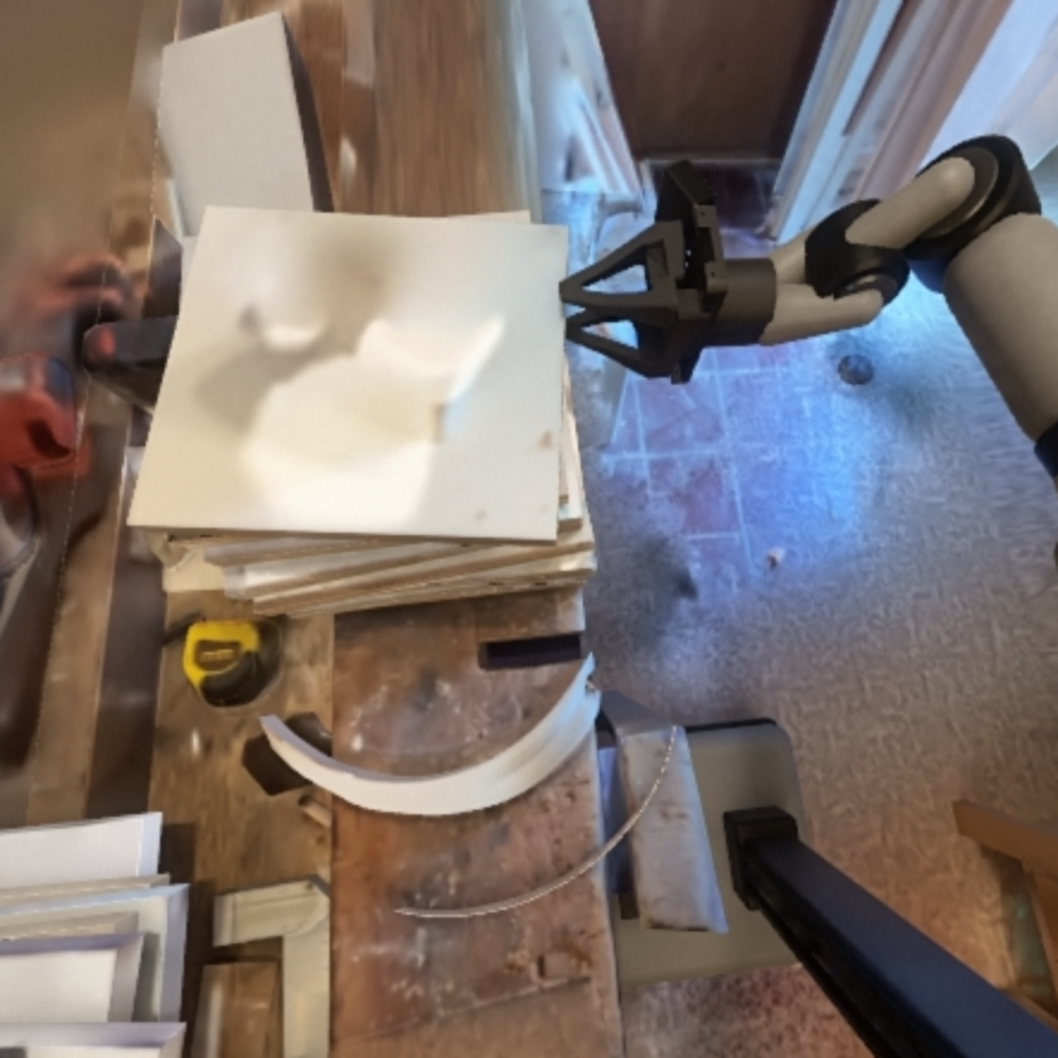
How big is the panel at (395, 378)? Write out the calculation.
True size ≈ 26.2 cm
Edge pixels: (164, 369), (563, 385)
Apparent size = √((563 - 164)² + (385 - 369)²) = 399 px
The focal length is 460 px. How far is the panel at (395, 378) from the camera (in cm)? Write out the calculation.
Depth = focal length × true size / apparent size = 460 × 26.2 / 399 = 30.2 cm
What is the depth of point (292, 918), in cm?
41.0
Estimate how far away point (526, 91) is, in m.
0.566
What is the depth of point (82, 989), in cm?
27.8
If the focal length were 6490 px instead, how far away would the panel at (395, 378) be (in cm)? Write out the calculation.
Depth = focal length × true size / apparent size = 6490 × 26.2 / 399 = 426.2 cm
